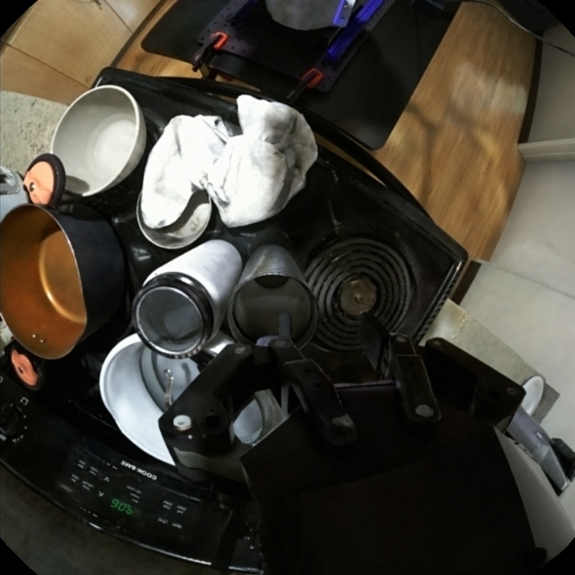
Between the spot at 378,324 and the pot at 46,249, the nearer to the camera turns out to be the spot at 378,324.
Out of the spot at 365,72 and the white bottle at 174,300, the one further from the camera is the spot at 365,72.
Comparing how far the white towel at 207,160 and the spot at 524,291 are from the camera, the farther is the spot at 524,291.
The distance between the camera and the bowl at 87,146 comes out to 284mm.
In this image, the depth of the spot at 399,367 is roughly 93mm.
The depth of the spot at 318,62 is 384mm.
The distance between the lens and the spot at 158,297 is 237mm.
